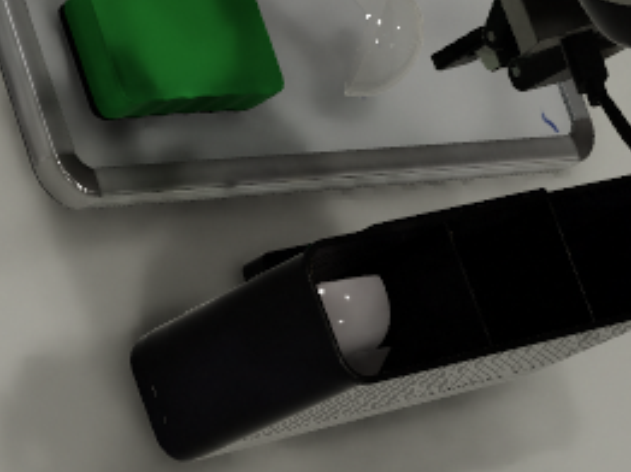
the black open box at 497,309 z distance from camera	2.14 m.
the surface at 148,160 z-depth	2.10 m.
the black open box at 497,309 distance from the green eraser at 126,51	0.20 m.
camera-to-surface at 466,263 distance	2.14 m.
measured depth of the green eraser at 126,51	2.08 m.
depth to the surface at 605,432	2.27 m.
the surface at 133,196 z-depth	2.08 m.
